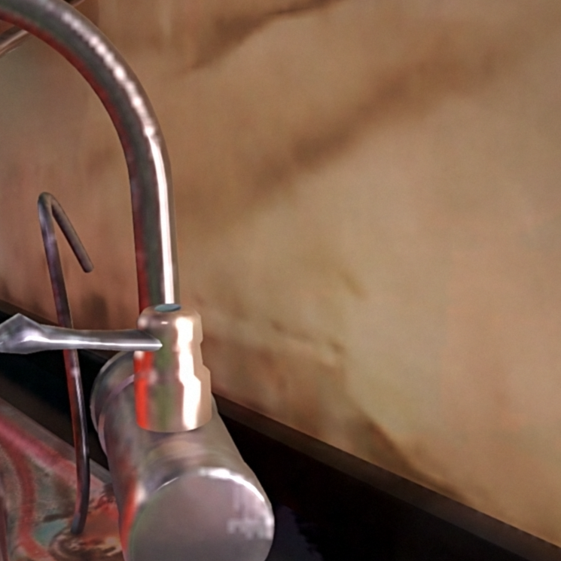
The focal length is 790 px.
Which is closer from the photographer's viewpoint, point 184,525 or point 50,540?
point 184,525

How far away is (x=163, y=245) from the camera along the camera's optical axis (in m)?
0.384

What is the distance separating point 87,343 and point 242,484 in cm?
8.3

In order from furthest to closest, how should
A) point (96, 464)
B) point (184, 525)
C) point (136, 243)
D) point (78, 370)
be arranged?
point (96, 464) → point (78, 370) → point (136, 243) → point (184, 525)

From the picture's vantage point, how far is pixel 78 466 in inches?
17.38

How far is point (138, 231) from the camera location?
384mm

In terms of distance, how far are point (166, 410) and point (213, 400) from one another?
0.287ft

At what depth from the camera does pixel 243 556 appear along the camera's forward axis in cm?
32.2

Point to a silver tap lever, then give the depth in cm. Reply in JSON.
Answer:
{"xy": [11, 331], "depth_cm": 29.9}

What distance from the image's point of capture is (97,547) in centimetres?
44.8

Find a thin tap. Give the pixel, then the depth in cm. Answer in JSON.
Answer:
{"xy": [45, 202], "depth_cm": 45.1}

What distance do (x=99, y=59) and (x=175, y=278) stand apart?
0.110 m

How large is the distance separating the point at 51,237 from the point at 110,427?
0.121m

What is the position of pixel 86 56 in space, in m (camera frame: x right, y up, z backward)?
(-0.089, 0.103, -0.359)

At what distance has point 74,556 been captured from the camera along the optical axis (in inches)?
17.33

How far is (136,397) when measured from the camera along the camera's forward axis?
1.135 ft

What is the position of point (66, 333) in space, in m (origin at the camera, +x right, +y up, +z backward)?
(-0.085, -0.021, -0.313)

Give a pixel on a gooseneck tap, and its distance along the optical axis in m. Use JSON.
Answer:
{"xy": [199, 549], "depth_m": 0.315}

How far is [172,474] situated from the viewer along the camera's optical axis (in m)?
0.307
